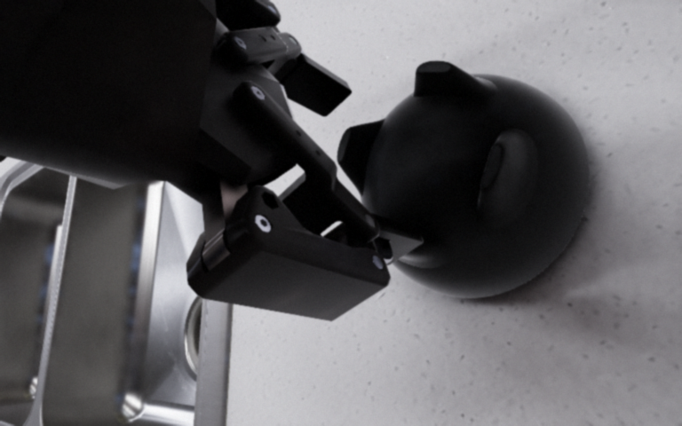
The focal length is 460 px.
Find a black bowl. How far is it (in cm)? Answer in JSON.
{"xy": [476, 189], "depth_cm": 19.9}
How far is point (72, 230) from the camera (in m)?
0.67
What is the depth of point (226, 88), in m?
0.15
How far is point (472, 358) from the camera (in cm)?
23.8
